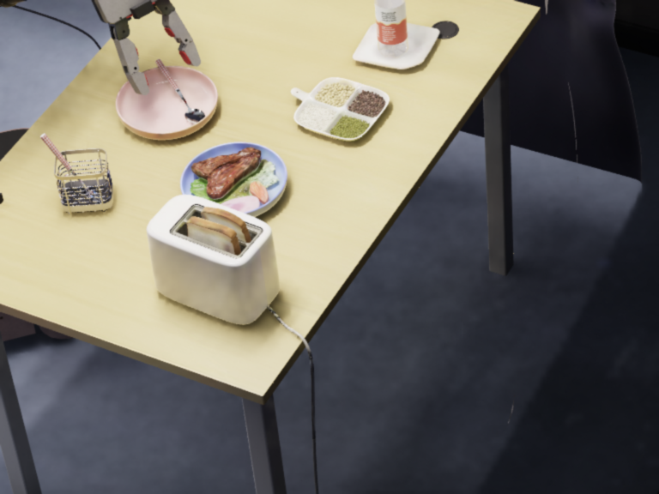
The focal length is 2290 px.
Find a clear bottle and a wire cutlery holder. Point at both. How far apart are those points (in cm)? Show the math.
Clear bottle: at (393, 21), depth ≈ 465.7 cm
Wire cutlery holder: at (67, 189), depth ≈ 450.9 cm
Gap in the image plane ≈ 73.1 cm
Depth gap = 465.7 − 450.9 = 14.8 cm
Distance = √(gap in the image plane² + depth gap²) = √(73.1² + 14.8²) = 74.6 cm
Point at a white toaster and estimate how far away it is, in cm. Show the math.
Position in the image: (205, 269)
Opposite edges: (146, 233), (279, 284)
Size in pixels = √((279 − 146)² + (284 − 233)²) = 142 px
Actual size ≈ 26.4 cm
Depth = focal length × actual size ÷ size in pixels = 2290 × 26.4 ÷ 142 = 425.7 cm
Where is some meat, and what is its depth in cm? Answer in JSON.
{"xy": [214, 189], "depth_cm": 443.7}
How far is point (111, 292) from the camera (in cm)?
430.4
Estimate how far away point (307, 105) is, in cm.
462.3
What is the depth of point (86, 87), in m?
4.739
